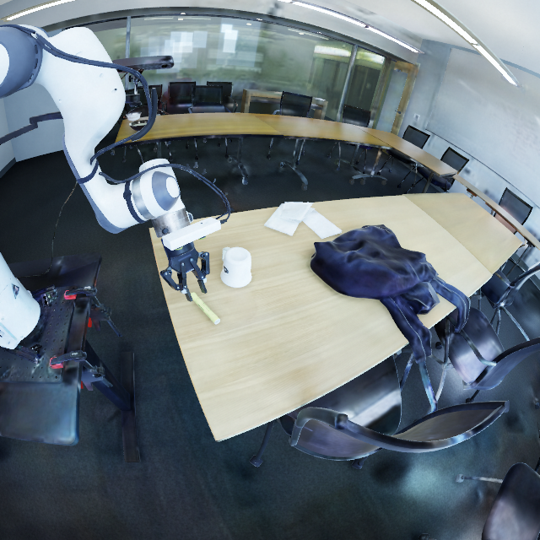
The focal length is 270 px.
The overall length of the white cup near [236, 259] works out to 4.6 inches.
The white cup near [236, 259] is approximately 3.2 inches in width.
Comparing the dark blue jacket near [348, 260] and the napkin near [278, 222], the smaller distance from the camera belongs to the dark blue jacket.
